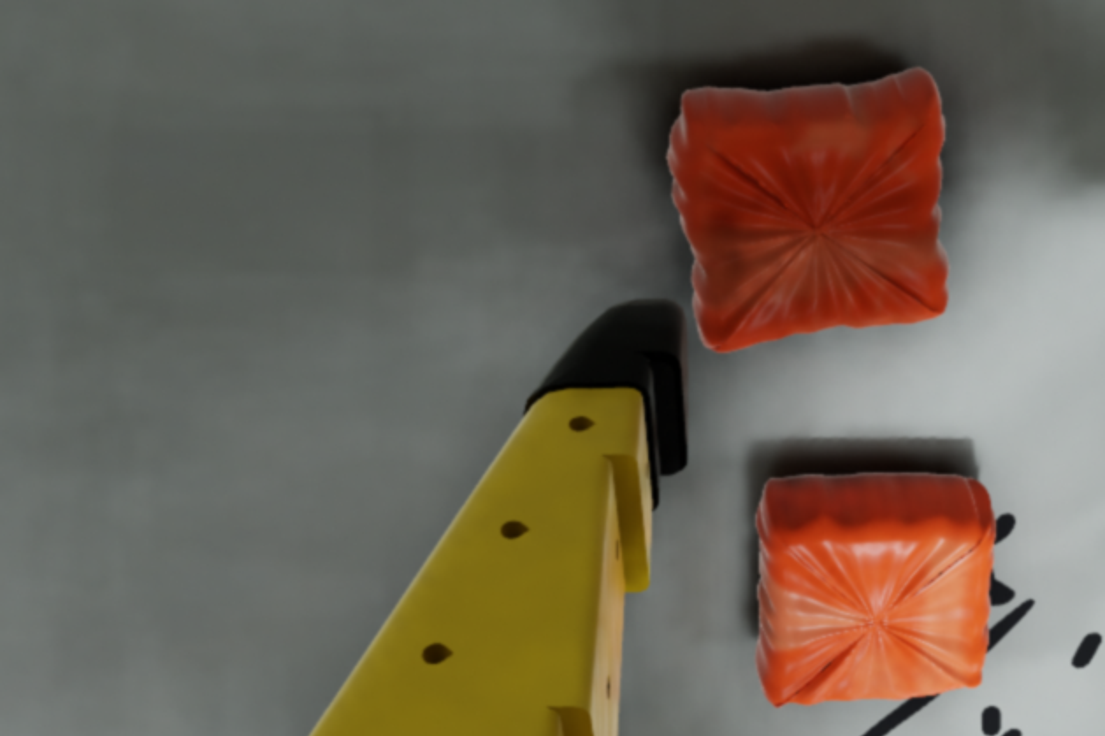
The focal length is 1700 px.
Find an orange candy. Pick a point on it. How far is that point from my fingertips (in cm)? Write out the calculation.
Where the fingertips would meet: pixel (861, 327), depth: about 12.8 cm
Orange candy: pixel (852, 218), depth: about 12.9 cm
Forward = object depth - fingertip depth = 12.9 - 12.8 = 0.1 cm
Right of the fingertips: about -0.1 cm
Down from the fingertips: about -0.8 cm
Total distance = sqrt(forward^2 + right^2 + down^2) = sqrt(0.1^2 + (-0.1)^2 + (-0.8)^2) = 0.8 cm
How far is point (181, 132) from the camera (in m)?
0.132
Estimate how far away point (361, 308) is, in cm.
14.0
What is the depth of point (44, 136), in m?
0.131
